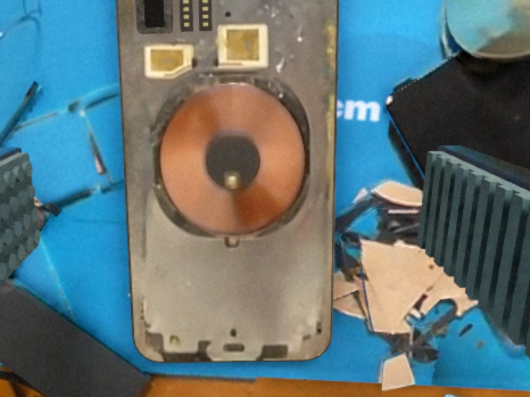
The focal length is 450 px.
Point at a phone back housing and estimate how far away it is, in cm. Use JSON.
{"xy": [204, 216], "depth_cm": 15.8}
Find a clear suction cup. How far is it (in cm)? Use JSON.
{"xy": [521, 0], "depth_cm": 13.9}
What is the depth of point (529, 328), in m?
0.07
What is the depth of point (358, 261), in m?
0.17
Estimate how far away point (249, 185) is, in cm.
15.6
